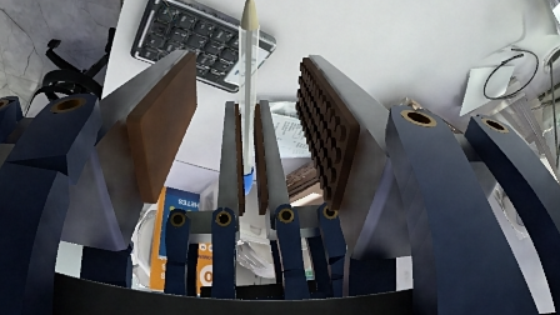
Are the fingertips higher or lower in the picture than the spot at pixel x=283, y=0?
Lower.
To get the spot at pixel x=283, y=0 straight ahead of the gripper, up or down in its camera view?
Up.
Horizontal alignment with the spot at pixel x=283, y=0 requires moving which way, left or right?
Right.
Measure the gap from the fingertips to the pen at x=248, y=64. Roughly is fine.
About 2 cm.
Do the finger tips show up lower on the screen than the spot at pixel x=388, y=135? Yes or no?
No.
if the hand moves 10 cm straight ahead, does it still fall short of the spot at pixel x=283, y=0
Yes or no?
Yes.
